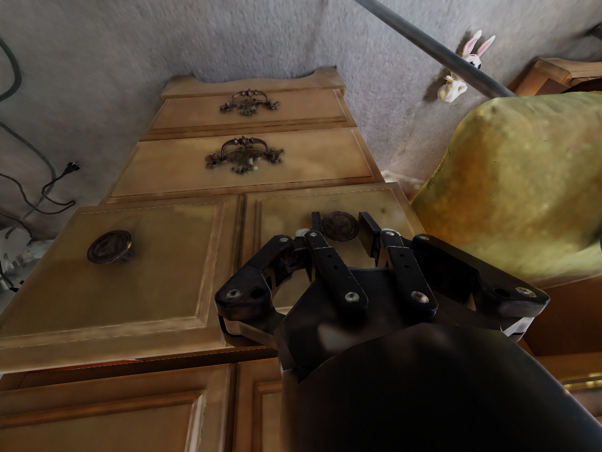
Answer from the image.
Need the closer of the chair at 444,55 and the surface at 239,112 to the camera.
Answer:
chair at 444,55
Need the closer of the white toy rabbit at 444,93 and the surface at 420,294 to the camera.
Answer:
surface at 420,294
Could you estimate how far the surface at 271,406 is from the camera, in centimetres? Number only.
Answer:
13
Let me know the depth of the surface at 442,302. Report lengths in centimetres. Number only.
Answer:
8
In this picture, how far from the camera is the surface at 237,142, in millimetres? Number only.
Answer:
276
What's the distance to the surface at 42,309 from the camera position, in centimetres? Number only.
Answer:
15
